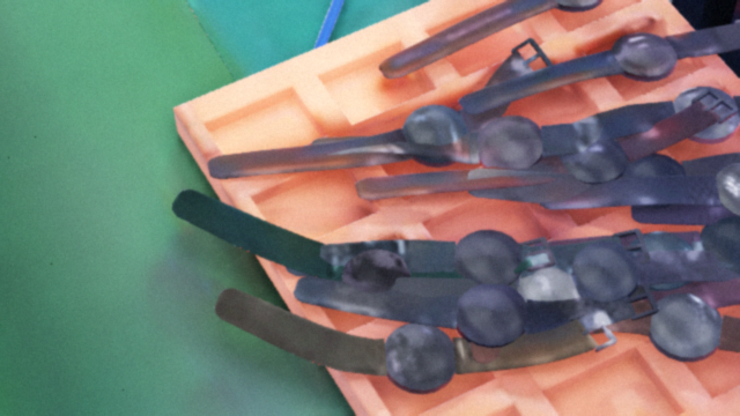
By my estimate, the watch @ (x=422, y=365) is 89.6 centimeters from the camera.
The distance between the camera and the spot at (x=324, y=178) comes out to 99.8 centimeters.
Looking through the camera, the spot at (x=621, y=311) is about 91.5 centimeters away.
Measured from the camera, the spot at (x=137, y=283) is 97.2 centimeters away.
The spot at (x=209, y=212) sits 96.0 centimeters from the camera.
